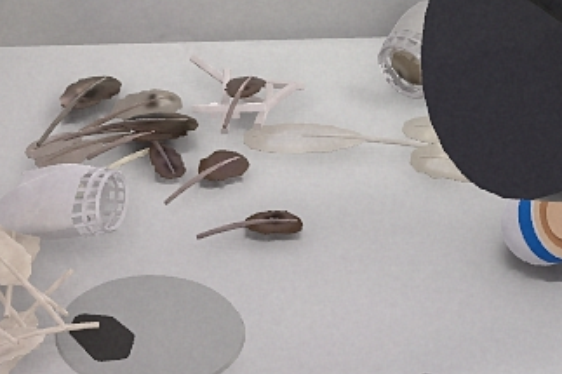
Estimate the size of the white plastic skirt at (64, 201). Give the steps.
Real size ≈ 4.2 cm
Endpoints: (0, 201), (128, 201)
Apparent size = 128 − 0 = 128 px
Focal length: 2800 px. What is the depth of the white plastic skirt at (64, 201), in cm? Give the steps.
Distance from the camera = focal length × real size / apparent size = 2800 × 4.2 / 128 = 91.9 cm
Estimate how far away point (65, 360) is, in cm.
83.9
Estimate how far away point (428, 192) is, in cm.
91.1
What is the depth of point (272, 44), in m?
0.978
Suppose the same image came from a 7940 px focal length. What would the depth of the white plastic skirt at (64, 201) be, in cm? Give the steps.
Distance from the camera = focal length × real size / apparent size = 7940 × 4.2 / 128 = 260.5 cm
